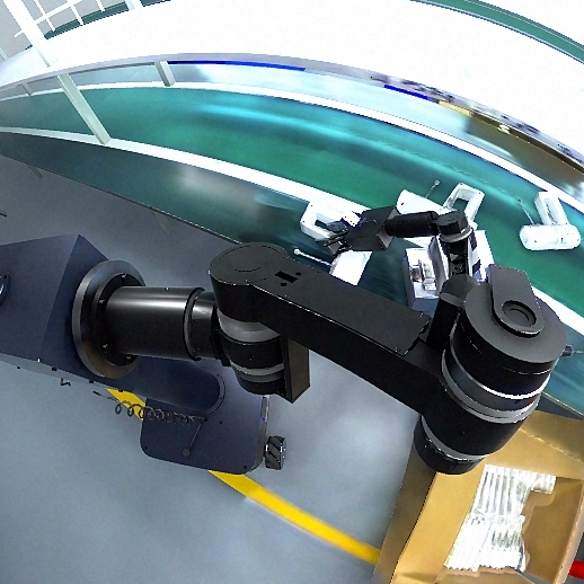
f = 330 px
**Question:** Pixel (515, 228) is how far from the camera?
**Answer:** approx. 80.3 centimeters

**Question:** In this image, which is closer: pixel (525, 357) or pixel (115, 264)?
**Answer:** pixel (525, 357)

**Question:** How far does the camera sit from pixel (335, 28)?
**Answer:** approx. 50.9 centimeters

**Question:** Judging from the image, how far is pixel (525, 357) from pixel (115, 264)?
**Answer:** approx. 45.3 centimeters

